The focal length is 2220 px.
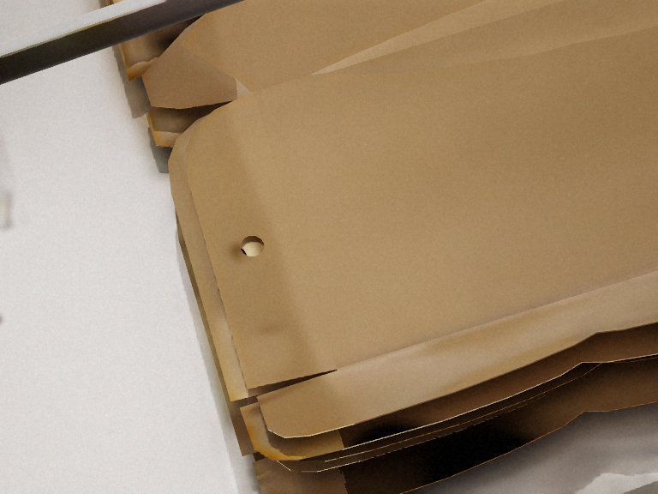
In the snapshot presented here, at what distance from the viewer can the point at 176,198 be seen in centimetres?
84.7

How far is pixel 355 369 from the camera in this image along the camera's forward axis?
0.81 m

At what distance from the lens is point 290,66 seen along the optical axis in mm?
868

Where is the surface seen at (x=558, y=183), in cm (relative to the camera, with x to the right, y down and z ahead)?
(8.6, -2.4, 83.5)

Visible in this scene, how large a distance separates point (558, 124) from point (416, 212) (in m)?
0.06

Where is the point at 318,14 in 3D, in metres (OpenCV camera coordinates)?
(-0.004, -0.091, 0.873)

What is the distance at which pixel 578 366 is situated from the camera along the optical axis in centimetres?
81.7

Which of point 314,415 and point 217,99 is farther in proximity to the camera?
point 217,99

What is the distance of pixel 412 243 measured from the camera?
0.83 m

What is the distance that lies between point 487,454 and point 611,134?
0.430 ft

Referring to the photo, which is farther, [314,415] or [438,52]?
[438,52]

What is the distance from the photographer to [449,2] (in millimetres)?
872

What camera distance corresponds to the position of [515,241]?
2.713ft

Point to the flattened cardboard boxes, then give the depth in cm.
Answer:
[364,198], 84.1 cm

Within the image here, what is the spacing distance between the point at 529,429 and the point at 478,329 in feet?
0.14

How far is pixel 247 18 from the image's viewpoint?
87.4 cm

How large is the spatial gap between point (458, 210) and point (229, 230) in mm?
87
